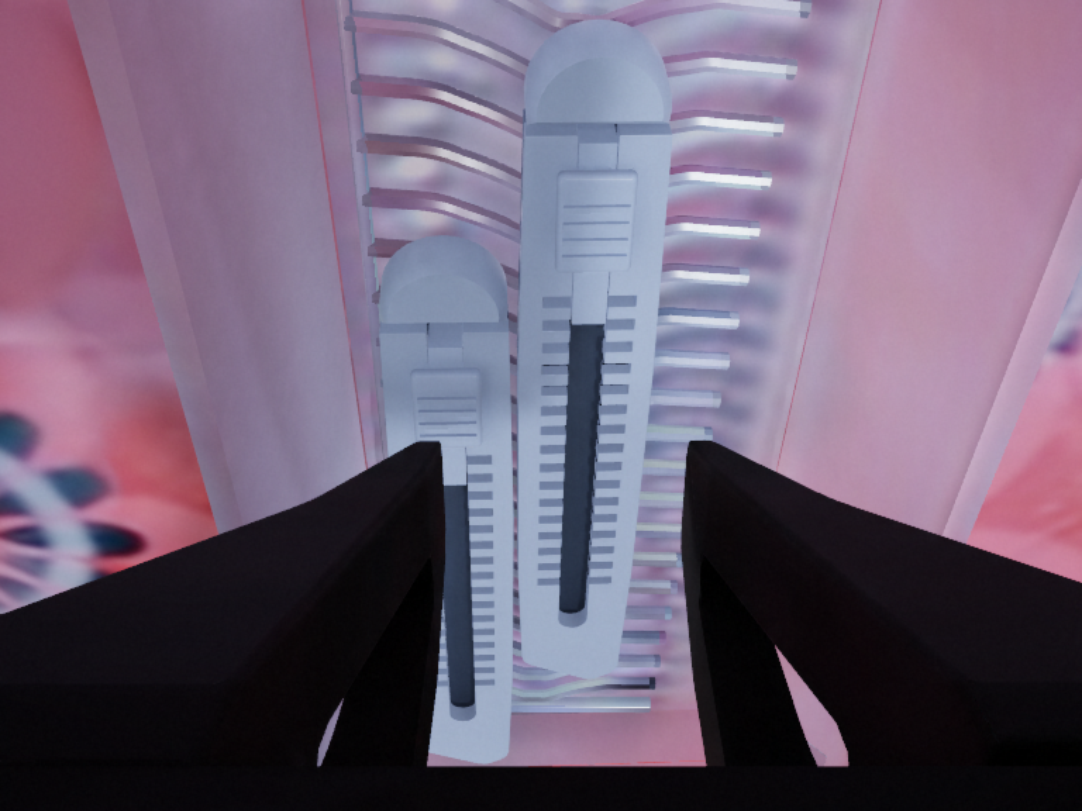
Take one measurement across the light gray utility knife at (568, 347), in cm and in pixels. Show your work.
Actual size ≈ 2.3 cm
Edge pixels: (517, 346), (655, 351)
Size in pixels = √((655 − 517)² + (351 − 346)²) = 138 px
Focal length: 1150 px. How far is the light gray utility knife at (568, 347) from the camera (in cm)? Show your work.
Distance = focal length × actual size ÷ size in pixels = 1150 × 2.3 ÷ 138 = 19.2 cm
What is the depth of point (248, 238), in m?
0.161
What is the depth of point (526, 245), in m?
0.179
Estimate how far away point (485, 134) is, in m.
0.184
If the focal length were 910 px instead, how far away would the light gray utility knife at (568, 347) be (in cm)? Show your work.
Distance = focal length × actual size ÷ size in pixels = 910 × 2.3 ÷ 138 = 15.2 cm
